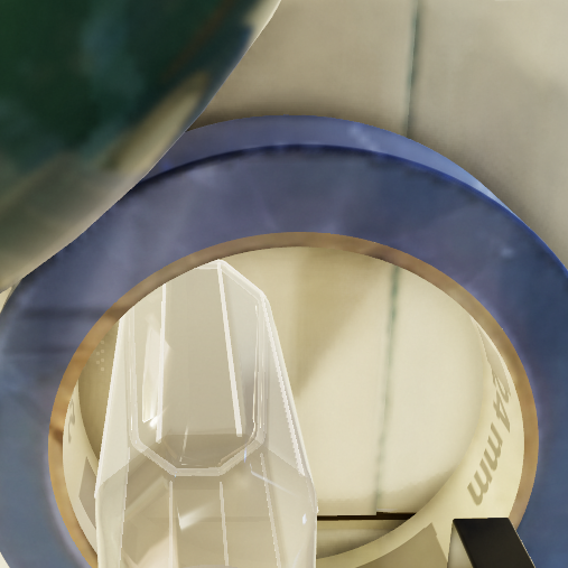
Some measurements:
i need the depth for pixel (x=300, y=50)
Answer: 6.4 inches.
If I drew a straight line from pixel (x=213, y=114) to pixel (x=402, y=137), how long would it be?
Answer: 1.3 inches.
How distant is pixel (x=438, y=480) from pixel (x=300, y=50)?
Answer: 3.5 inches.
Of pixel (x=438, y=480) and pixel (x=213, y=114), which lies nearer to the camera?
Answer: Pixel (x=213, y=114).
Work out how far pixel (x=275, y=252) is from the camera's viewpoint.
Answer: 6.9 inches.
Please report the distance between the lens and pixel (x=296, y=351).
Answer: 7.2 inches.
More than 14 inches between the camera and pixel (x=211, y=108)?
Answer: No.
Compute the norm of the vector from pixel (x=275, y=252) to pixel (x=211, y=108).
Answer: 1.1 inches.
